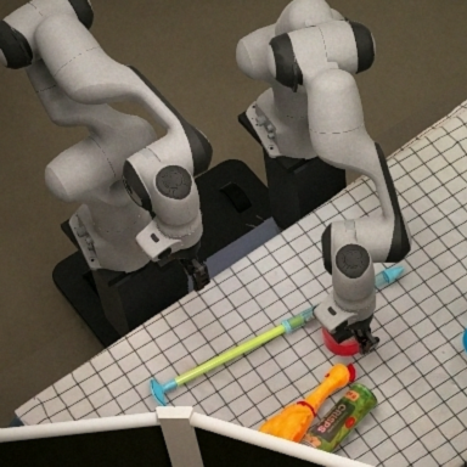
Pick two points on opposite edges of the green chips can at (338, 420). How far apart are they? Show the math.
Physical size ≈ 6.2 cm
Edges: (328, 411), (350, 431)
Size in pixels = sqrt((350 - 328)^2 + (431 - 411)^2) = 30 px
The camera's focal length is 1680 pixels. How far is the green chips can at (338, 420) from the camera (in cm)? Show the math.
Distance = focal length * physical size / size in pixels = 1680 * 6.2 / 30 = 347.2 cm
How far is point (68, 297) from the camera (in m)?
4.431
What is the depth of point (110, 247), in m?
3.724
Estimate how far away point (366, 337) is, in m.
3.563
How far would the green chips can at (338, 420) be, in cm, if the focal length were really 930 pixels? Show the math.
Distance = focal length * physical size / size in pixels = 930 * 6.2 / 30 = 192.2 cm
